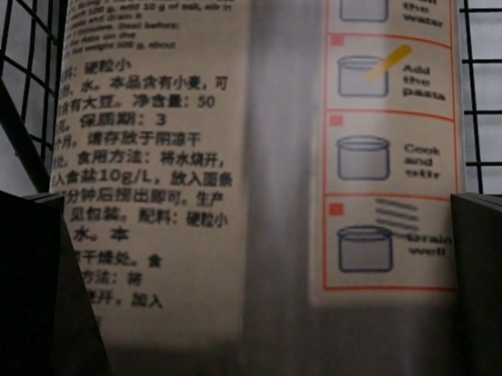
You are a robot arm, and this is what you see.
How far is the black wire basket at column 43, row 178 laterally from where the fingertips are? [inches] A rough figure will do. Around 2 in to the left.
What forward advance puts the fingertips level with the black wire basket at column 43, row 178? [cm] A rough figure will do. It's 1 cm.
